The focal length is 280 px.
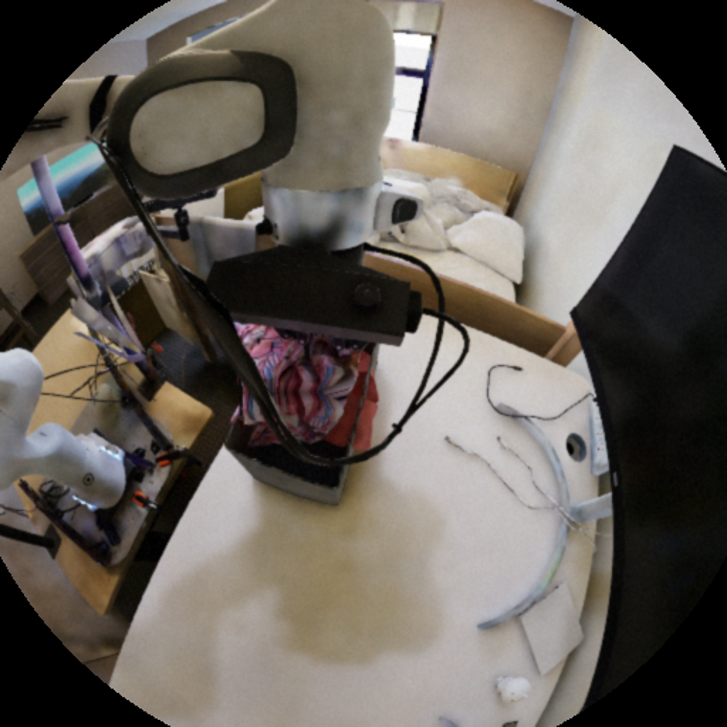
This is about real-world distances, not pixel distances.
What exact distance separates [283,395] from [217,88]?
312 millimetres

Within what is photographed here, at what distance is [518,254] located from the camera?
4.177 ft

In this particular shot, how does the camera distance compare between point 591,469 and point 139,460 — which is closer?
point 591,469

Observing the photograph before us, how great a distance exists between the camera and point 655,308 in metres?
0.21

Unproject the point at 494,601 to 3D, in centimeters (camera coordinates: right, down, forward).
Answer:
(20.8, 37.6, 30.2)

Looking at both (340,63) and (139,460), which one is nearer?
(340,63)

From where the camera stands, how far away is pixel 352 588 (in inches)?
12.43

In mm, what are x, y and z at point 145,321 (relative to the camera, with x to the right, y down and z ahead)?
(-1403, -270, 1435)

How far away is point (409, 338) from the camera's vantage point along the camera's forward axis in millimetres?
601

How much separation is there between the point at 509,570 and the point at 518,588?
43mm

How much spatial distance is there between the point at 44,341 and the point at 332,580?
1498 millimetres

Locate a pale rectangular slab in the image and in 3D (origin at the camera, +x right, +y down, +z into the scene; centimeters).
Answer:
(548,619), at (31.4, 43.4, 26.2)

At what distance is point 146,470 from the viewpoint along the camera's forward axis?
0.50 metres

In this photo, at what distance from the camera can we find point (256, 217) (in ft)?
4.45

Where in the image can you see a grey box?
(242,438)

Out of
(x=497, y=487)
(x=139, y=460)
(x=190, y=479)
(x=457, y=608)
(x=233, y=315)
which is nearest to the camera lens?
(x=233, y=315)

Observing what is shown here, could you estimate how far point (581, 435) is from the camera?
0.49 m

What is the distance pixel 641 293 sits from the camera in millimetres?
242

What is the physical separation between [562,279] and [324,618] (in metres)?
1.33
